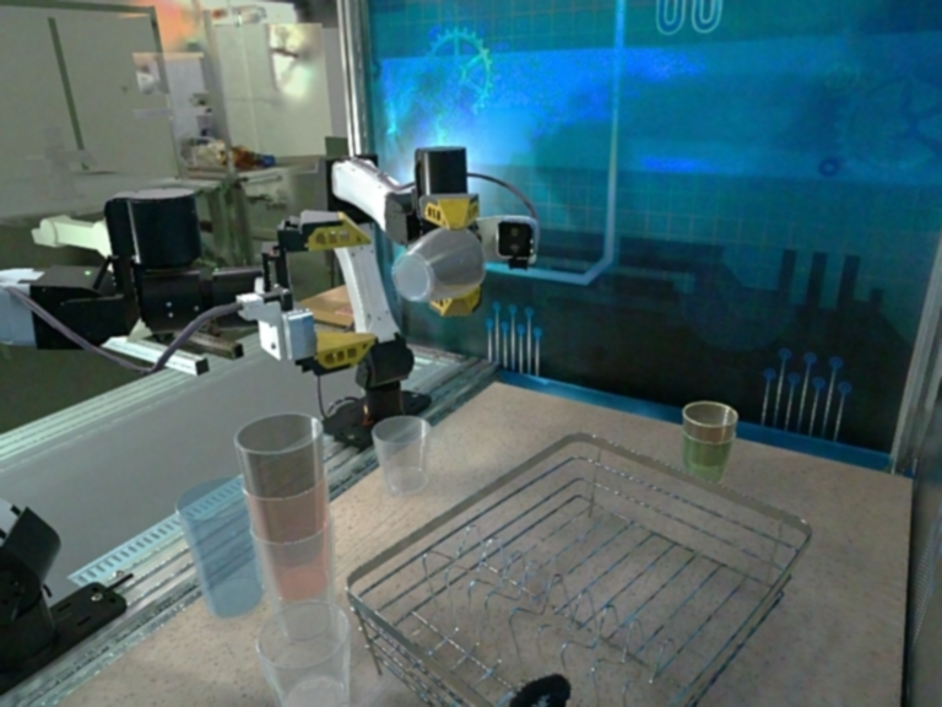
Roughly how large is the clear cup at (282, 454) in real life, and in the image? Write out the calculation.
Actual size ≈ 7.8 cm
Edges: (240, 463), (323, 447)
Size in pixels = √((323 - 240)² + (463 - 447)²) = 85 px
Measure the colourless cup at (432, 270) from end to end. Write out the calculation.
Actual size ≈ 9.7 cm
Edges: (397, 288), (482, 246)
Size in pixels = √((482 - 397)² + (288 - 246)²) = 95 px
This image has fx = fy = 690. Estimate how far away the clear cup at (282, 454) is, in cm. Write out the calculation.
Depth = focal length · actual size / size in pixels = 690 · 7.8 / 85 = 63.3 cm
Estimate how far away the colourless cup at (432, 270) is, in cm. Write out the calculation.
Depth = focal length · actual size / size in pixels = 690 · 9.7 / 95 = 70.5 cm
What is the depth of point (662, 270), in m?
1.170
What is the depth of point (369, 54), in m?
1.345
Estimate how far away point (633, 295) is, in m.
1.214
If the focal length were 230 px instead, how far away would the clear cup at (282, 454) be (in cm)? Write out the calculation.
Depth = focal length · actual size / size in pixels = 230 · 7.8 / 85 = 21.1 cm
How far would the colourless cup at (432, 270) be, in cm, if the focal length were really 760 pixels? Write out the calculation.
Depth = focal length · actual size / size in pixels = 760 · 9.7 / 95 = 77.6 cm
